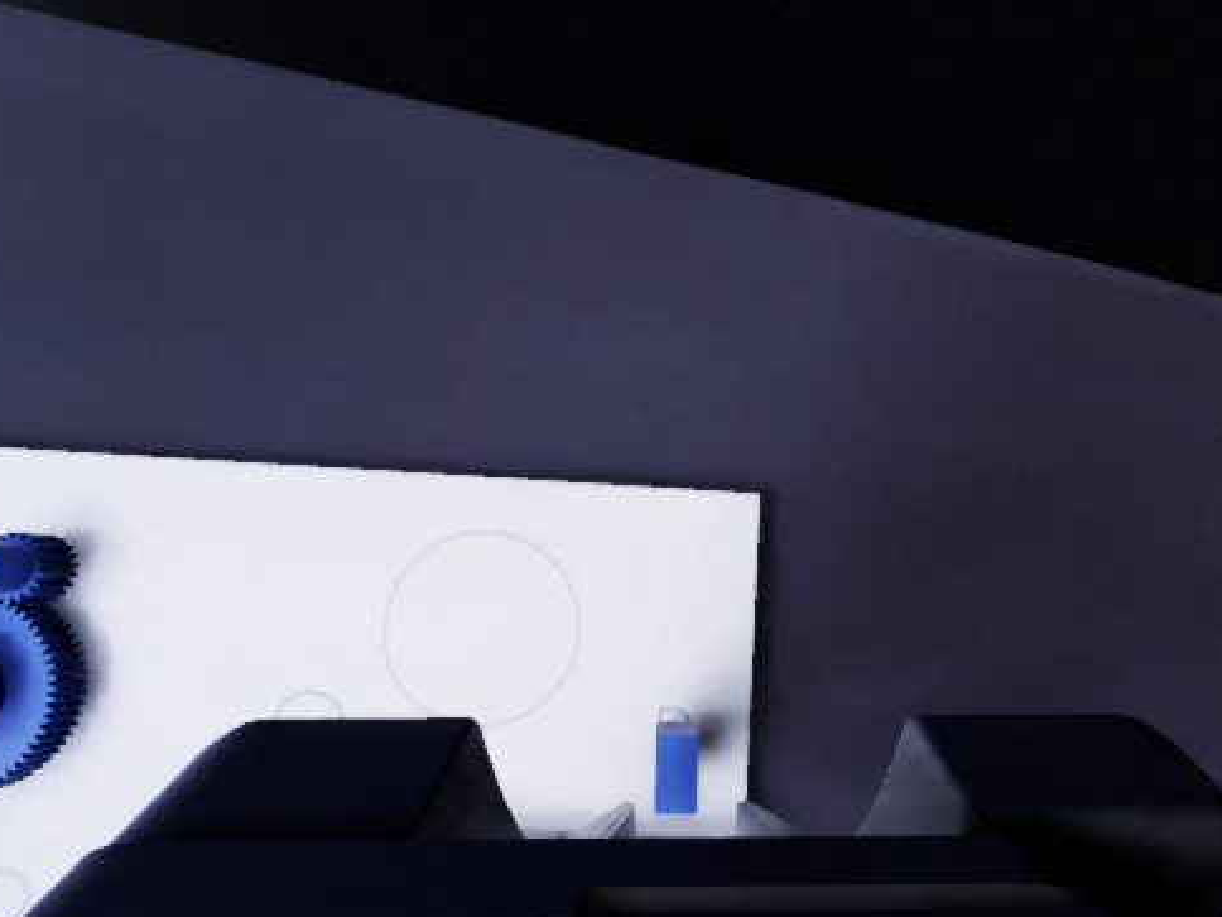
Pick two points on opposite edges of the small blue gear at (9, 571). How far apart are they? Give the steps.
Physical size ≈ 2.1 cm
Endpoints: (7, 533), (12, 603)
Size in pixels = √((12 − 7)² + (603 − 533)²) = 70 px
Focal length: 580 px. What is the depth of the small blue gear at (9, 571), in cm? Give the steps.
Distance = focal length × physical size / size in pixels = 580 × 2.1 / 70 = 17.4 cm
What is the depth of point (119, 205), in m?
0.21
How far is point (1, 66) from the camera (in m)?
0.21
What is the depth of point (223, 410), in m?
0.20
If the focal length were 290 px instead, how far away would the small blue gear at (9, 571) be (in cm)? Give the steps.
Distance = focal length × physical size / size in pixels = 290 × 2.1 / 70 = 8.7 cm
